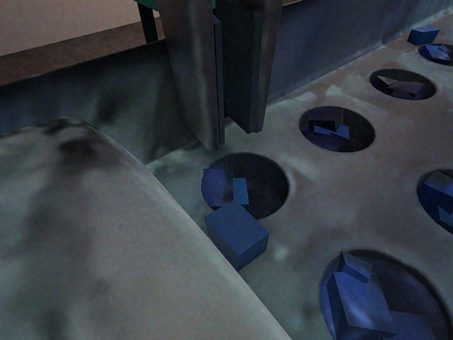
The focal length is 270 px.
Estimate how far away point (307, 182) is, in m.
0.10
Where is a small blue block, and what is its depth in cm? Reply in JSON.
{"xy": [249, 234], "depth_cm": 7.8}
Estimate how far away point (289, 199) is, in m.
0.10
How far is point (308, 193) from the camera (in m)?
0.10
